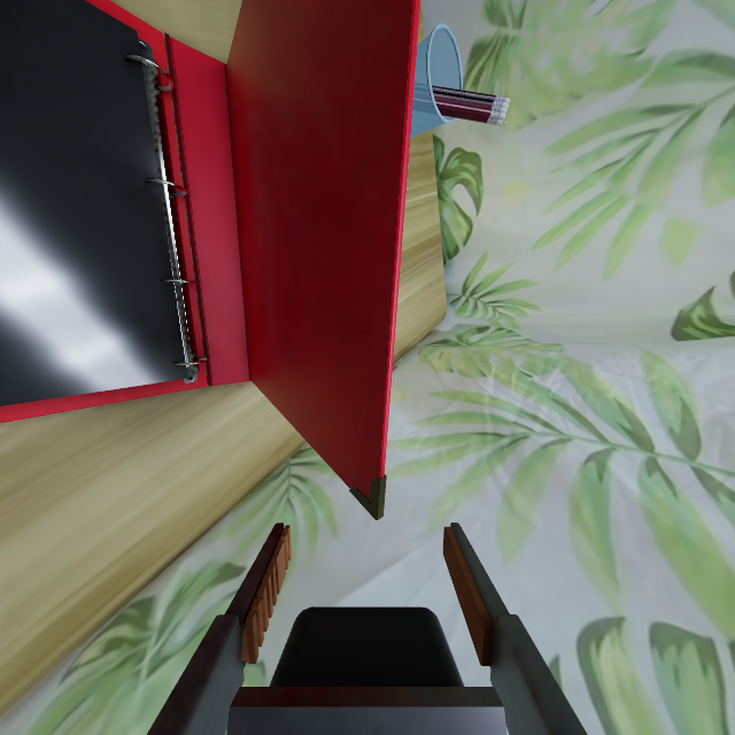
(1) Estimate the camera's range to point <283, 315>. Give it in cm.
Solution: Estimated at 19.8 cm.
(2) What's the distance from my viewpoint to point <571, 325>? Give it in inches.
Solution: Its depth is about 19.6 in.
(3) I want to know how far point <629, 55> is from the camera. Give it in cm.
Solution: About 32.7 cm from the camera.
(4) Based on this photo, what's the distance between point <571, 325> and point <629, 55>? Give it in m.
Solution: It's about 0.377 m.
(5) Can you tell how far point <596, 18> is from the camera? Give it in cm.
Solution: 32.9 cm from the camera.
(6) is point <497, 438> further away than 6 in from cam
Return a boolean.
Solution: true
